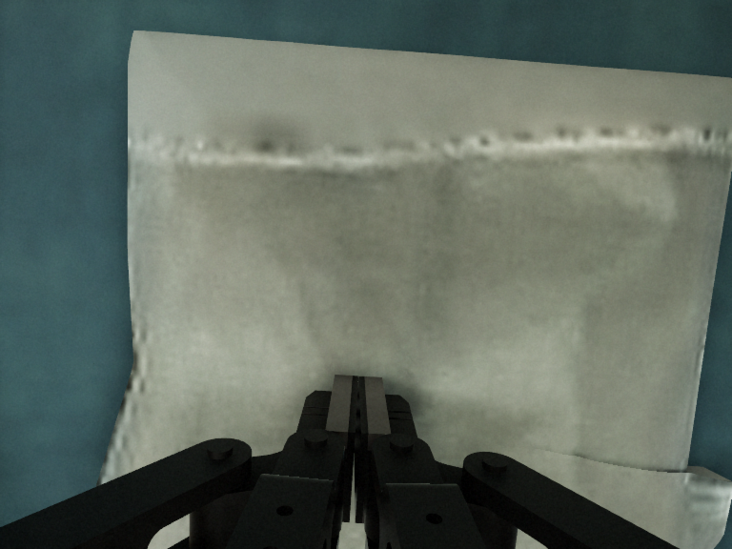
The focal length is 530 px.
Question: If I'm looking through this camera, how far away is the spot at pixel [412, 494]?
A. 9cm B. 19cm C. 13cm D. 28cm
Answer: A.

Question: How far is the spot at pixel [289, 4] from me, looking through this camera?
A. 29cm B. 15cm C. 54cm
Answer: B.

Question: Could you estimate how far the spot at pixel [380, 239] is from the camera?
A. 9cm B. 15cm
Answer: B.

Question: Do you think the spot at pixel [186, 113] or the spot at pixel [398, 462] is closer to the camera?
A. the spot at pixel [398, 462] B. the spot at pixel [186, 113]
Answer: A.

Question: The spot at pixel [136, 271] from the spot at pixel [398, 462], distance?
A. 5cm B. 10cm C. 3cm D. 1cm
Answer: B.

